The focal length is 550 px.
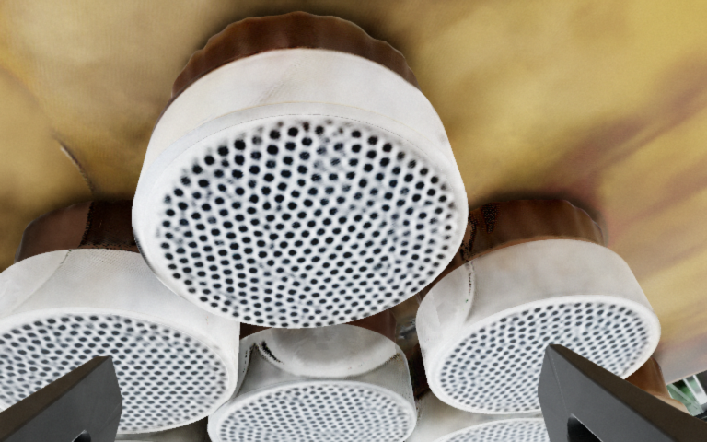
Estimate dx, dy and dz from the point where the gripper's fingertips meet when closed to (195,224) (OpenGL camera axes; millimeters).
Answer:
(-34, 31, -18)

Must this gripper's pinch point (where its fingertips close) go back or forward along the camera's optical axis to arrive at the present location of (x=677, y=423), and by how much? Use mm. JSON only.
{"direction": "back", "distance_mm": 38}

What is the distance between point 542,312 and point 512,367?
0.035m

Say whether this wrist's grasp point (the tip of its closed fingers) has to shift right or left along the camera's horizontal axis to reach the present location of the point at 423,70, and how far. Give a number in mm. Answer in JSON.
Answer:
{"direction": "right", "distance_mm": 25}

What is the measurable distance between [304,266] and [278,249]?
1.0 centimetres

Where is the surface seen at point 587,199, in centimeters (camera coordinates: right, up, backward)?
(9.0, 0.8, -21.0)

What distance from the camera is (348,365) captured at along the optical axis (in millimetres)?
199

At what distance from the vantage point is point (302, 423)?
217mm

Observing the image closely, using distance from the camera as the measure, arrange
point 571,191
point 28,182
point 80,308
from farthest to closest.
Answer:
1. point 571,191
2. point 28,182
3. point 80,308

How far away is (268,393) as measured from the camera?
7.77 inches

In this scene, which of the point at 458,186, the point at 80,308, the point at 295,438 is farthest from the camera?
the point at 295,438

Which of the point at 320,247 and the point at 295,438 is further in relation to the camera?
the point at 295,438

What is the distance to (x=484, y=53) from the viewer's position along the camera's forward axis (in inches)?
6.34

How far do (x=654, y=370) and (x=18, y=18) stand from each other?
32.2 cm

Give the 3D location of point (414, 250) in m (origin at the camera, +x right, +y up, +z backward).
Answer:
(0.017, -0.008, -0.148)

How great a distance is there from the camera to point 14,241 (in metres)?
0.200

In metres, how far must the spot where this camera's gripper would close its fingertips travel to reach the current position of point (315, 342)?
0.088

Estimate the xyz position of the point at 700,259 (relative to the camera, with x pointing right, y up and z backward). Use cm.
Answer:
(15.5, -1.7, -24.5)

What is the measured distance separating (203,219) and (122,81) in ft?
0.182

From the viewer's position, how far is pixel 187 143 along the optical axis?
0.116m

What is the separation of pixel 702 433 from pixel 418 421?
0.614 ft

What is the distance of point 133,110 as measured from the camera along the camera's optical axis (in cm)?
16.4

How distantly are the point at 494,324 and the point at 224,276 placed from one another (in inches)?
3.48

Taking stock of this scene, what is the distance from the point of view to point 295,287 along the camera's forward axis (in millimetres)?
155

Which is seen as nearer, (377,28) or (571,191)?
(377,28)

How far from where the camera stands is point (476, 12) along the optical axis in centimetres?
15.1

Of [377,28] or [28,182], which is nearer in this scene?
[377,28]
